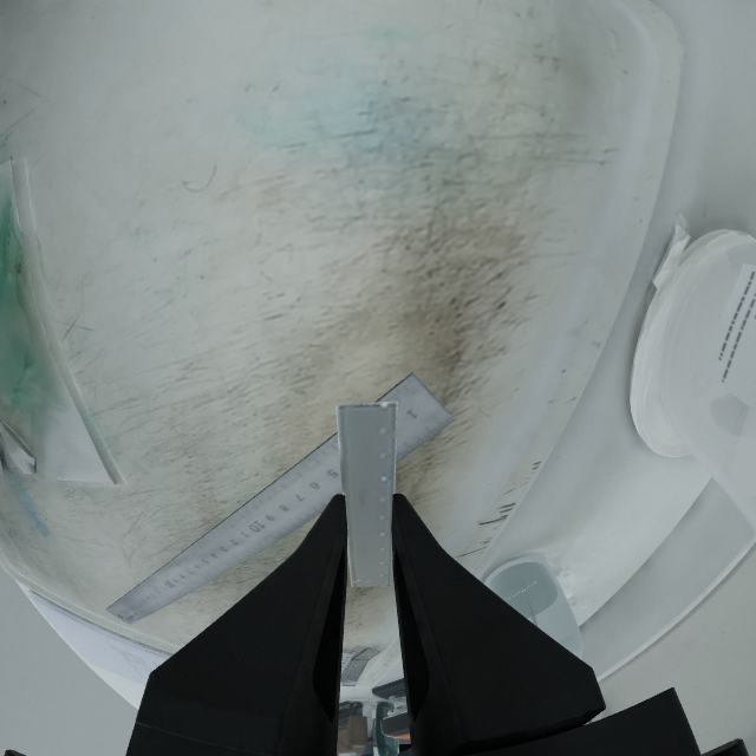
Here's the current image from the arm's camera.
| sideways move to the steel ruler at (279, 516) | 40 mm to the left |
| tool-frame up/down offset to the steel ruler at (279, 516) | 39 mm down |
| the steel ruler at (279, 516) forward distance from tips along the tool axis | 33 mm |
